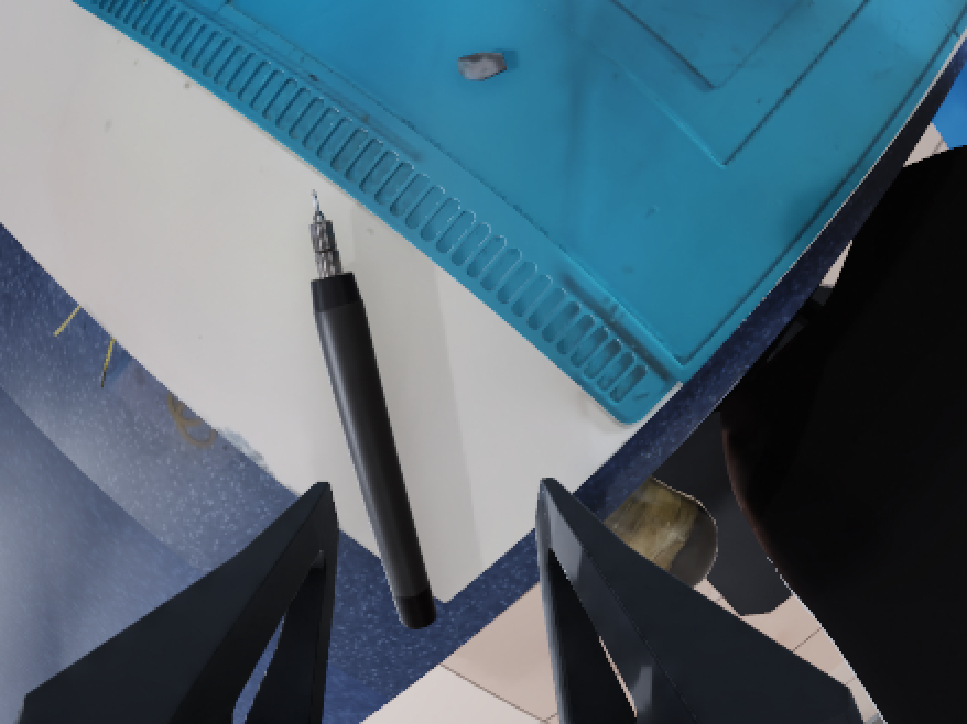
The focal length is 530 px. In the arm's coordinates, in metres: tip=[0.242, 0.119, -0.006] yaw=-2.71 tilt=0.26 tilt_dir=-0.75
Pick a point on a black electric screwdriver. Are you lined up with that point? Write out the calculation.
Black electric screwdriver: at (335, 304)
Spot straight below the gripper: (460, 384)
Error right in the picture ~ -0.039 m
Error up in the picture ~ 0.032 m
Picture right, in the arm's axes = (cos(yaw), sin(yaw)) = (cos(-2.71), sin(-2.71)) = (-0.908, -0.418)
Picture up, in the arm's axes = (-sin(yaw), cos(yaw)) = (0.418, -0.908)
Move = error right * picture right + error up * picture up = -0.039 * (-0.908, -0.418) + 0.032 * (0.418, -0.908) = (0.049, -0.013) m
Target = tip + move = (0.242, 0.119) + (0.049, -0.013) = (0.291, 0.106) m
Distance to move = sqrt(0.049**2 + (-0.013)**2) = 0.051 m
Lined up (within 0.02 m)? 0.051 >= 0.02, so no
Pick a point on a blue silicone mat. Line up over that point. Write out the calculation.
Blue silicone mat: at (741, 67)
Spot straight below the gripper: (460, 384)
Error right in the picture ~ 0.099 m
Error up in the picture ~ 0.122 m
Picture right, in the arm's axes = (cos(yaw), sin(yaw)) = (cos(-2.71), sin(-2.71)) = (-0.908, -0.418)
Picture up, in the arm's axes = (-sin(yaw), cos(yaw)) = (0.418, -0.908)
Move = error right * picture right + error up * picture up = 0.099 * (-0.908, -0.418) + 0.122 * (0.418, -0.908) = (-0.039, -0.152) m
Target = tip + move = (0.242, 0.119) + (-0.039, -0.152) = (0.203, -0.033) m
Distance to move = sqrt((-0.039)**2 + (-0.152)**2) = 0.157 m
Lined up before moving (within 0.02 m)? 0.157 >= 0.02, so no
